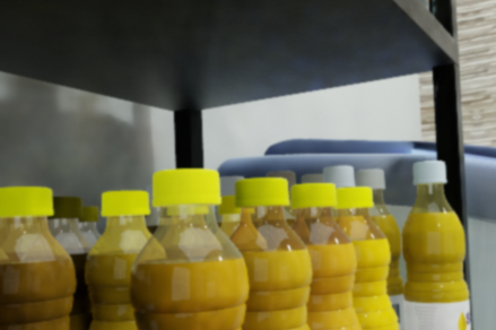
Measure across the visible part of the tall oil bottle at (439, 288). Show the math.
True span ≈ 6.1 cm
Endpoints: (403, 290), (467, 287)
Span in pixels = √((467 − 403)² + (290 − 287)²) = 64 px
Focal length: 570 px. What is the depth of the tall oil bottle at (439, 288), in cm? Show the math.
Depth = focal length × true span / span in pixels = 570 × 6.1 / 64 = 54.3 cm
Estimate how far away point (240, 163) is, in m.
0.836
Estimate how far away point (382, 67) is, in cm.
63.3
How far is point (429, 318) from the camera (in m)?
0.545
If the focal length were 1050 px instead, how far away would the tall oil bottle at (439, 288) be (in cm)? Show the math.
Depth = focal length × true span / span in pixels = 1050 × 6.1 / 64 = 100.1 cm
